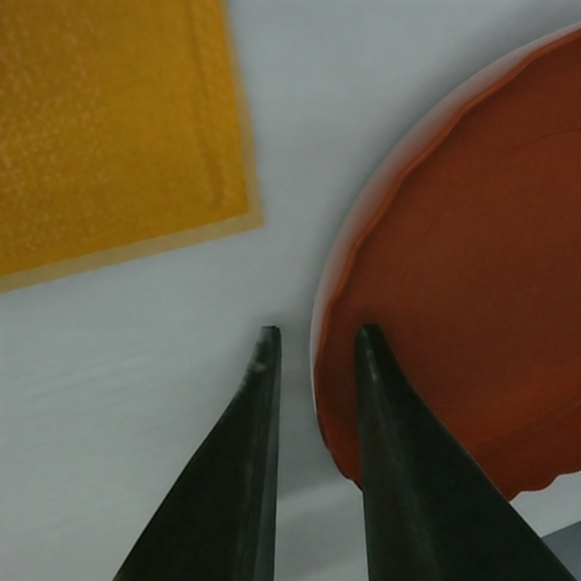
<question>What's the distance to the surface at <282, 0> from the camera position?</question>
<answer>10.3 centimetres</answer>
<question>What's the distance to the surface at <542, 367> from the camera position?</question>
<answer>19.4 centimetres</answer>
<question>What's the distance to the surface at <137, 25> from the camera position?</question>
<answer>9.5 centimetres</answer>
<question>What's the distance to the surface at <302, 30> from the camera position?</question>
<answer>10.7 centimetres</answer>
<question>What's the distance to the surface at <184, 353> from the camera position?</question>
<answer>14.1 centimetres</answer>
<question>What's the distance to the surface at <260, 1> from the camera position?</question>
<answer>10.2 centimetres</answer>
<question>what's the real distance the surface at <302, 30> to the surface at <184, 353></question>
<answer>8.9 centimetres</answer>
